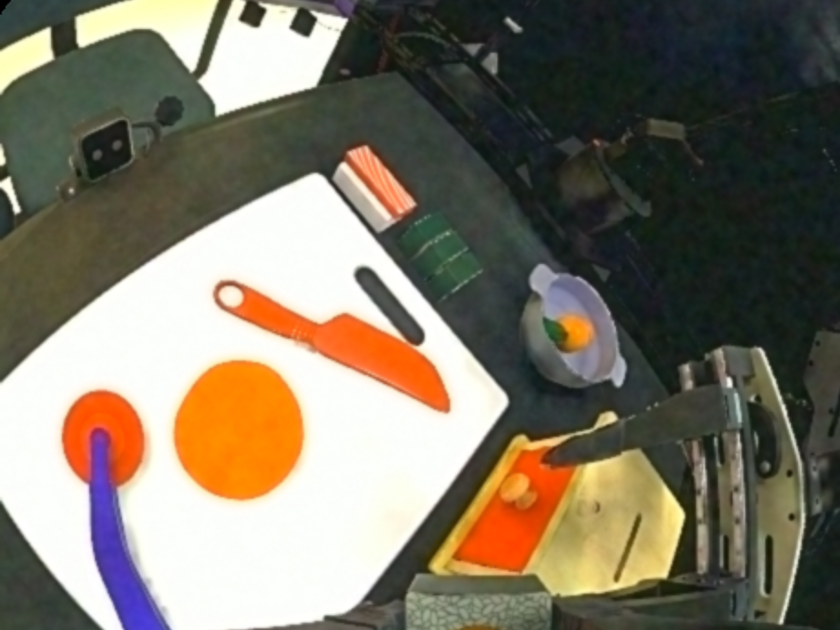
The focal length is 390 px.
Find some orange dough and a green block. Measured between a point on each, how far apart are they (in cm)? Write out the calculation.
Orange dough: at (243, 399), depth ≈ 21.7 cm
Green block: at (434, 226), depth ≈ 33.0 cm
Difference across the image ≈ 17.6 cm
Depth difference = 33.0 - 21.7 = 11.3 cm
Straight-line distance = √(difference across the image² + depth difference²) = √(17.6² + 11.3²) = 20.9 cm
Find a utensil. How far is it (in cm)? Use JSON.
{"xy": [101, 432], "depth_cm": 15.1}
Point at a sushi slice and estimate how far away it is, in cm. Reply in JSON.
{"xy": [505, 616], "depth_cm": 7.8}
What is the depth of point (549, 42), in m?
0.494
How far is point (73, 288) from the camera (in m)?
0.170
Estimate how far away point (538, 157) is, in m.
0.483
